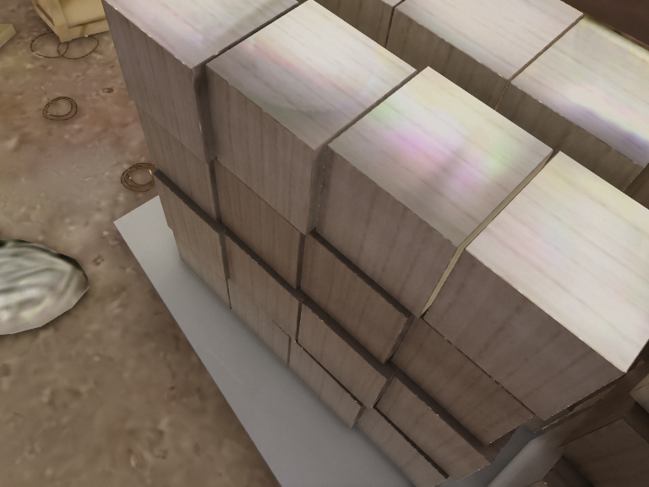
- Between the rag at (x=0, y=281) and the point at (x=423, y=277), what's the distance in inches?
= 19.5
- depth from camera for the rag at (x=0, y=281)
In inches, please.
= 23.8
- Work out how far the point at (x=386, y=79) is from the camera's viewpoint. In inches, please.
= 13.0
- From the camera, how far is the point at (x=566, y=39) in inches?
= 14.2
